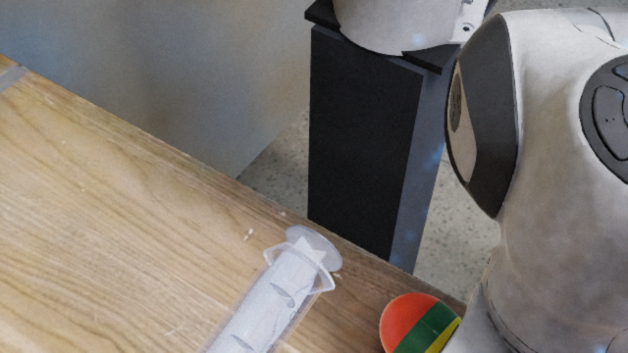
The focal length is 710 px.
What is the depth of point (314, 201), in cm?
102.4
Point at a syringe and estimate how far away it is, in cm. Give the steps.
Location: (265, 303)
Edge pixels: (245, 285), (300, 322)
Span in pixels = sqrt((300 - 245)^2 + (322 - 285)^2) = 66 px
Actual span ≈ 4.8 cm
Depth = focal length * actual span / span in pixels = 710 * 4.8 / 66 = 51.6 cm
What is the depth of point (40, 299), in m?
0.564
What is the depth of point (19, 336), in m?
0.543
